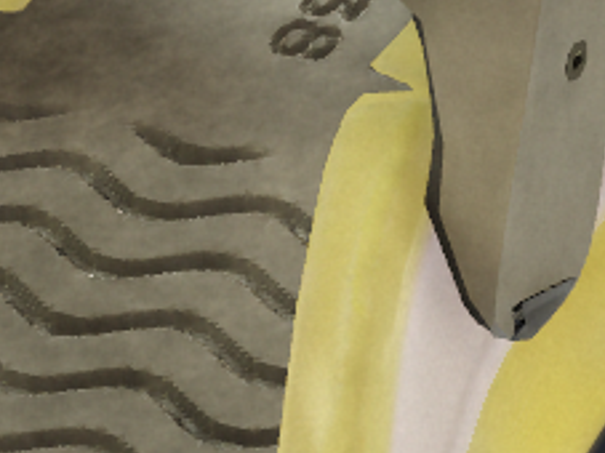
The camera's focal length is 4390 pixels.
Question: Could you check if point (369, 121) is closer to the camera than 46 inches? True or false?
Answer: True.

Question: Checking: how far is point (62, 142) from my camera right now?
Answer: 19.2 inches.

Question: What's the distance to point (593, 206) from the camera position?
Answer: 19.0 inches.

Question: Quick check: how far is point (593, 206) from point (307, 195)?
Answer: 1.3 inches.

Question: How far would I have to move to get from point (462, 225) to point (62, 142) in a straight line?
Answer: 1.9 inches.

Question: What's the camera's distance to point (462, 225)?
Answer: 18.4 inches.

